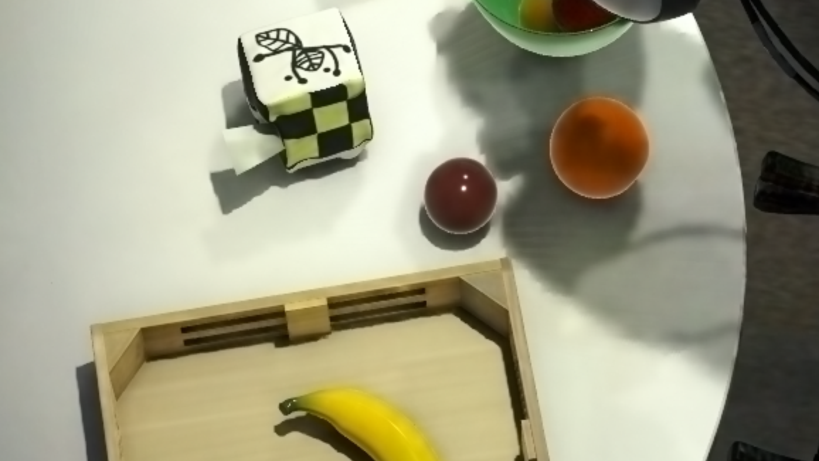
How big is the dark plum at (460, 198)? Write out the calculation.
Real span ≈ 5.5 cm
Edges: (460, 157), (460, 234)
Span in pixels = 234 − 157 = 77 px
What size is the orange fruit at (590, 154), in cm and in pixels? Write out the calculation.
Real span ≈ 7.2 cm
Edges: (563, 182), (633, 112)
Span in pixels = √((633 − 563)² + (182 − 112)²) = 99 px
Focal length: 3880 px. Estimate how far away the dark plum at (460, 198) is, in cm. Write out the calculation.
Depth = focal length × real span ÷ span in pixels = 3880 × 5.5 ÷ 77 = 277.1 cm
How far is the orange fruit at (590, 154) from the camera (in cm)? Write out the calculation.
Depth = focal length × real span ÷ span in pixels = 3880 × 7.2 ÷ 99 = 282.2 cm
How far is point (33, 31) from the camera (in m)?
2.893
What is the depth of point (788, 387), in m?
3.570
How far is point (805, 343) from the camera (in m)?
3.590
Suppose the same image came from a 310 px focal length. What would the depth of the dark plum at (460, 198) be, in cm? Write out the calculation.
Depth = focal length × real span ÷ span in pixels = 310 × 5.5 ÷ 77 = 22.1 cm
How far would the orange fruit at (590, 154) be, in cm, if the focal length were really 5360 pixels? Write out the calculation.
Depth = focal length × real span ÷ span in pixels = 5360 × 7.2 ÷ 99 = 389.8 cm
